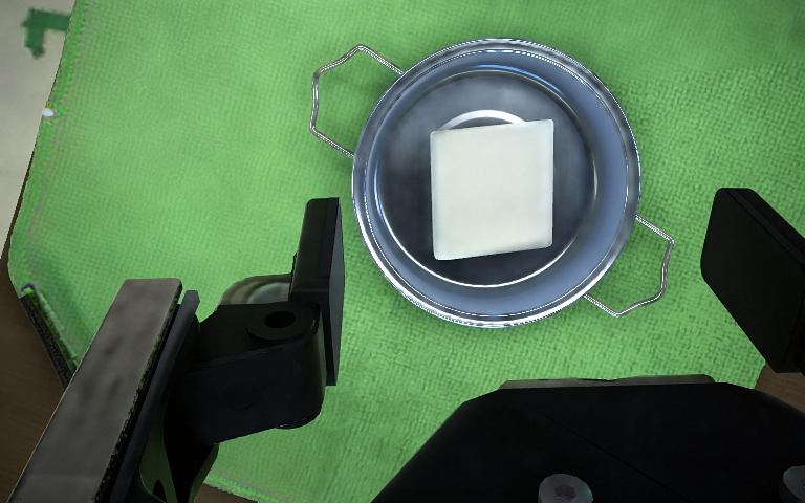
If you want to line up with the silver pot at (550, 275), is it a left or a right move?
right
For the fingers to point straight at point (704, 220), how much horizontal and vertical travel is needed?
93 mm right / 51 mm down
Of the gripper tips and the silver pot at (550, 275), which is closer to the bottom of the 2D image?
the silver pot at (550, 275)
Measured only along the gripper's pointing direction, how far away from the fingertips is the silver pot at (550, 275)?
87 mm
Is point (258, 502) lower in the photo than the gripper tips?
yes
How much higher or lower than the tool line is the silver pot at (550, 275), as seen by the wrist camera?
69 mm down
